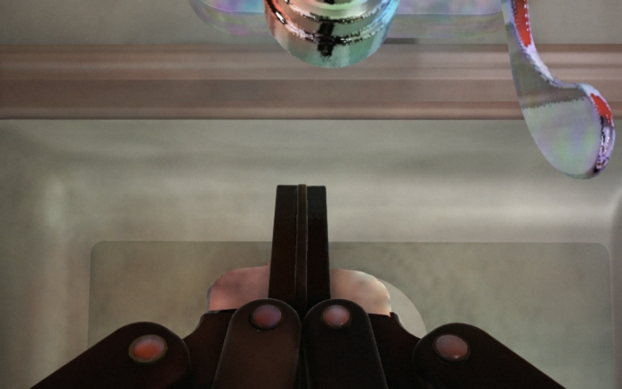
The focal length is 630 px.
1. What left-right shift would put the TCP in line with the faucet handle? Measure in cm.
Right: 7.7 cm
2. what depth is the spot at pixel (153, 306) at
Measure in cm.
Approx. 38.5 cm
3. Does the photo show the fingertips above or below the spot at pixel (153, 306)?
Above
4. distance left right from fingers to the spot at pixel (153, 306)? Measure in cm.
Left: 9.5 cm
